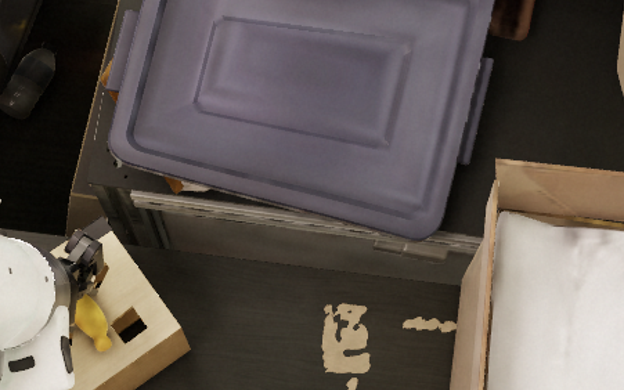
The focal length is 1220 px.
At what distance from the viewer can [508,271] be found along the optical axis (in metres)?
1.084

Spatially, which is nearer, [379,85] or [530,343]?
[530,343]

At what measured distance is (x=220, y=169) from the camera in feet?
4.148

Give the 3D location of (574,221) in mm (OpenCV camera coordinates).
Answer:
(242, 25, 1115)

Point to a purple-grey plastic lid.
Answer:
(321, 42)

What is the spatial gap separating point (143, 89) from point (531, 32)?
1.462ft

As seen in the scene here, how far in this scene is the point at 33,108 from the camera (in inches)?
86.14

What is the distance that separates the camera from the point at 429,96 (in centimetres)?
128.8

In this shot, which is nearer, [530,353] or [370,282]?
[530,353]

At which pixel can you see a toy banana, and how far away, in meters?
(89, 314), 1.187 meters

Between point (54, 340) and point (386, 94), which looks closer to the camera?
point (54, 340)

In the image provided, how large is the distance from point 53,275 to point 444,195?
1.519ft

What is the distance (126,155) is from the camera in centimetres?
125.2

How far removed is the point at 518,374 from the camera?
1.051 m

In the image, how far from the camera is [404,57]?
4.230 ft

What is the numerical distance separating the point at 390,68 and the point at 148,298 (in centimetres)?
34.8

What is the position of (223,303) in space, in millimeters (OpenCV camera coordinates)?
(-98, 120, 1357)

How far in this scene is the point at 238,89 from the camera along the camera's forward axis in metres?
1.274

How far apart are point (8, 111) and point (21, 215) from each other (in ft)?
0.608
